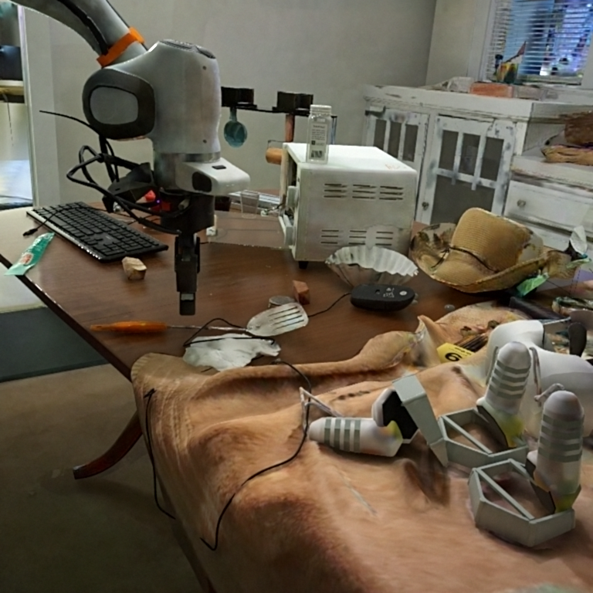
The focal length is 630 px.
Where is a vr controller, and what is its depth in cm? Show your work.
Position in the image: (554, 454)
Edge pixels: (495, 531), (583, 428)
Span in the image = √((583 - 495)² + (531 - 428)²) = 135 px
True span ≈ 11.6 cm
Distance = focal length × true span / span in the image = 630 × 11.6 / 135 = 54.1 cm
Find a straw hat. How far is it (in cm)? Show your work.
Position in the image: (474, 260)
Edge pixels: (475, 296), (511, 220)
Span in the image = √((511 - 475)² + (296 - 220)²) = 84 px
True span ≈ 15.0 cm
Distance = focal length × true span / span in the image = 630 × 15.0 / 84 = 112.5 cm
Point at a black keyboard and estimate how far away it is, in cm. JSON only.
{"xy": [101, 233], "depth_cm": 131.9}
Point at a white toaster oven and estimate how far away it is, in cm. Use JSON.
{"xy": [310, 200], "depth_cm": 116.5}
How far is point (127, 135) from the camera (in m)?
0.80
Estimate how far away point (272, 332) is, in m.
0.90
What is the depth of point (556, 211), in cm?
245.5
